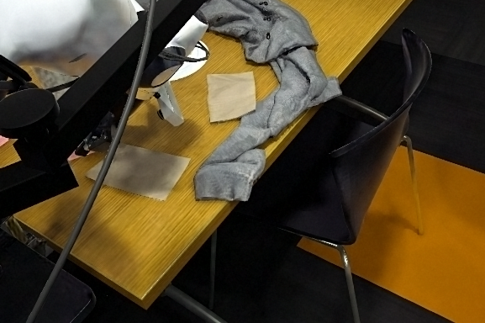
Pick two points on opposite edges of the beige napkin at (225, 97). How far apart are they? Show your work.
Physical span: about 10.0 cm
Edge pixels: (207, 99), (255, 96)
Apparent span = sqrt((255 - 207)^2 + (99 - 96)^2) = 48 px
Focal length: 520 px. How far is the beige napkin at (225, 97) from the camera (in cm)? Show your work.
Distance from the camera = focal length * physical span / apparent span = 520 * 10.0 / 48 = 108.3 cm
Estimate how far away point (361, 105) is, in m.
2.02
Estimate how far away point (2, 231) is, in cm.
72.8
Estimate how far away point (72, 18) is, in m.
0.41
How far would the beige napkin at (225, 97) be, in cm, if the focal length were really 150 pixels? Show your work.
Distance from the camera = focal length * physical span / apparent span = 150 * 10.0 / 48 = 31.2 cm
